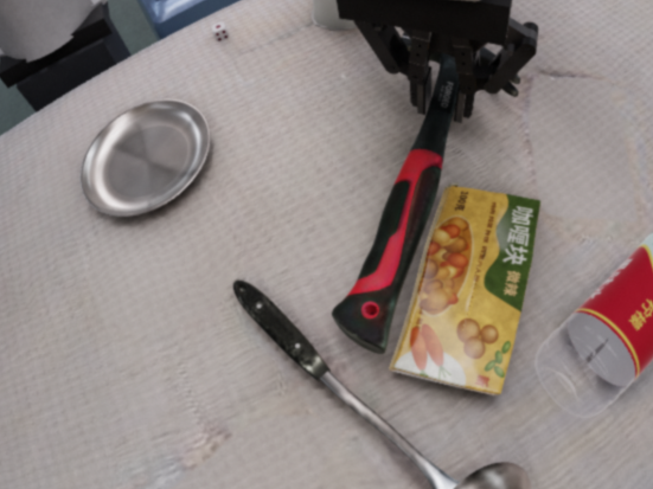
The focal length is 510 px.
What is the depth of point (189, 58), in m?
0.554
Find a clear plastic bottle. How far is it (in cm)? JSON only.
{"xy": [627, 315], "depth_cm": 24.3}
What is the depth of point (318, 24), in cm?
53.6
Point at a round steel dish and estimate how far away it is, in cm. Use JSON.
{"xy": [149, 133], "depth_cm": 50.0}
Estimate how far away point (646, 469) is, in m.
0.233
